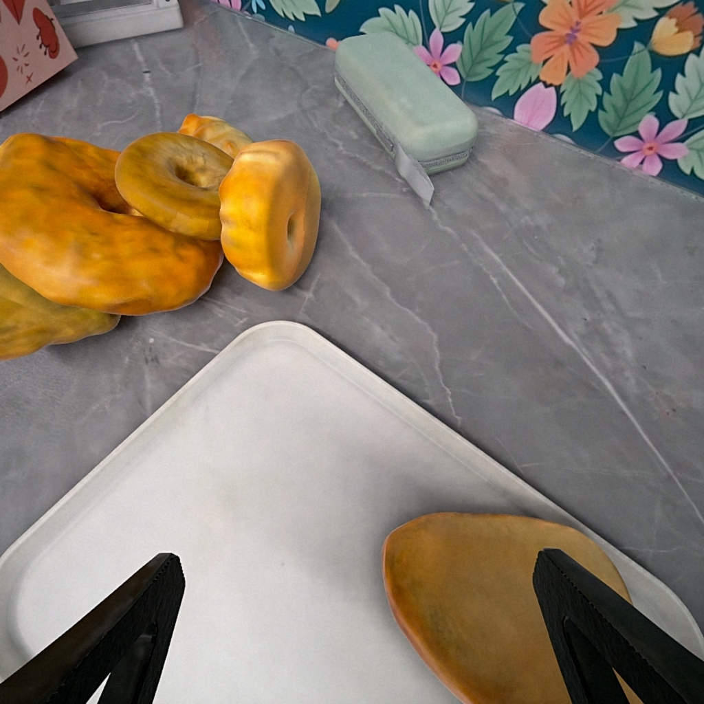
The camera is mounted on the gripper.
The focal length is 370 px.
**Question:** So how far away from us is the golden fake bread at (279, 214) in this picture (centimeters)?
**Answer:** 22.4 cm, roughly.

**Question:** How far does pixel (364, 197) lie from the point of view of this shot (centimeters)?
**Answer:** It's about 33.0 cm away.

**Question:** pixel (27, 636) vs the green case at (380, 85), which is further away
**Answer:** I think the green case at (380, 85).

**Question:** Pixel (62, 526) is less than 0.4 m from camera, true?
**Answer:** Yes.

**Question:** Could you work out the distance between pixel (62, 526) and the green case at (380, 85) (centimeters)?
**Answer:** Close to 39.9 cm.

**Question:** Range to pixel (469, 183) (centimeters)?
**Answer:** Roughly 34.8 cm.

